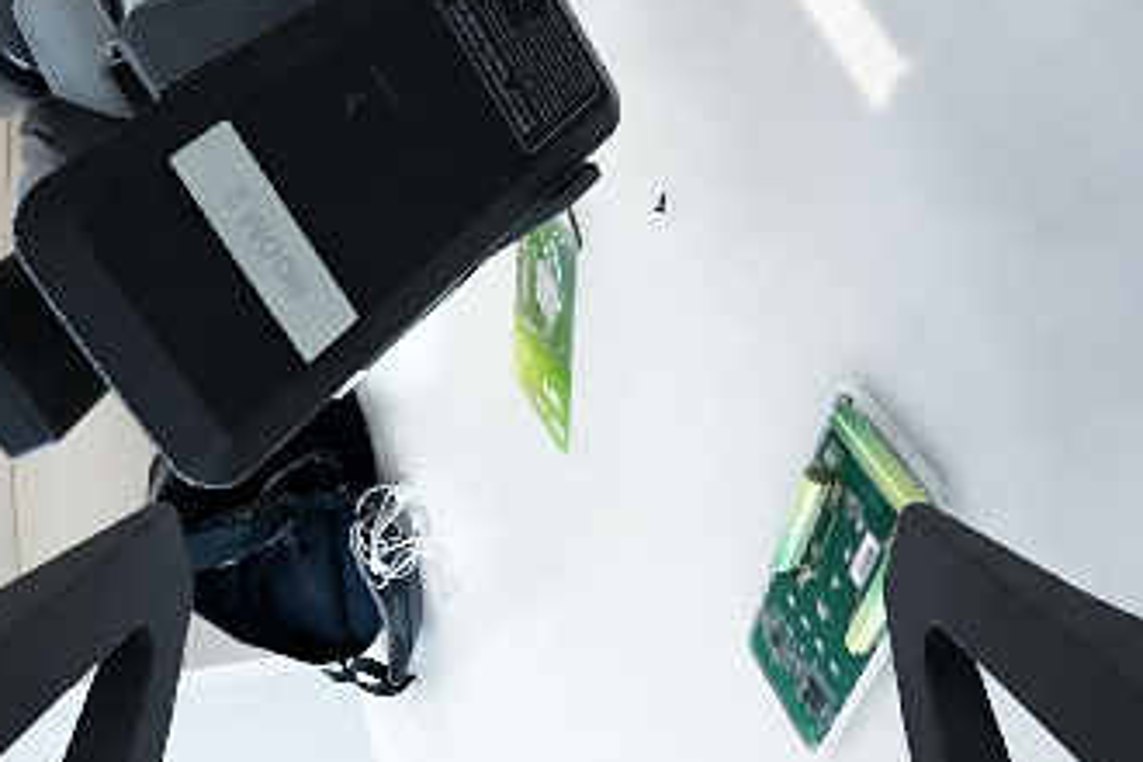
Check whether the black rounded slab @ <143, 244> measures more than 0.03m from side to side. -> yep
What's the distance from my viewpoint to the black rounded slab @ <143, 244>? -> approx. 154mm
